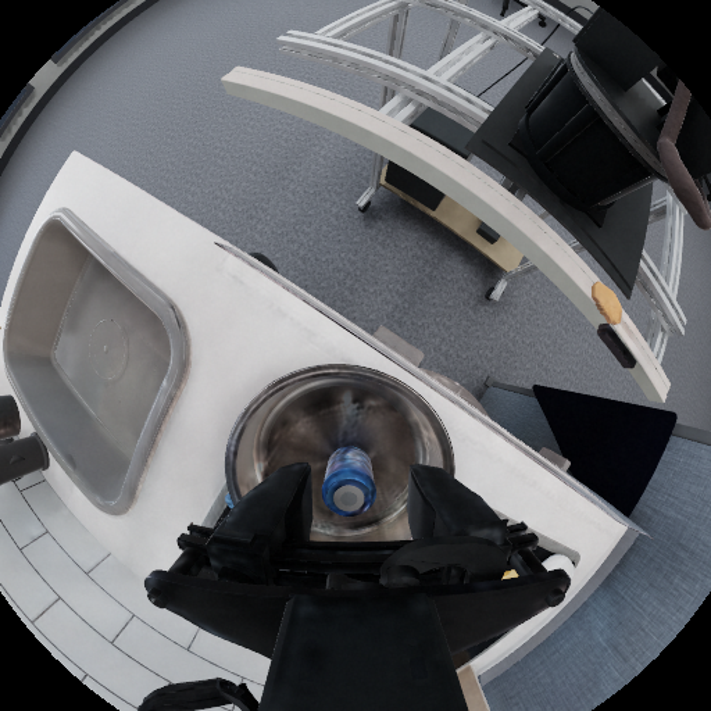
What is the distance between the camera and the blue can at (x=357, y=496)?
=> 104 millimetres
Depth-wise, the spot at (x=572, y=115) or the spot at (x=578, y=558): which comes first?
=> the spot at (x=572, y=115)
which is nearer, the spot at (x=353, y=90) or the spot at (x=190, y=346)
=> the spot at (x=190, y=346)
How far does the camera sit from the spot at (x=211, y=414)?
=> 150 millimetres
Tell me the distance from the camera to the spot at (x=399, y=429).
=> 140 millimetres
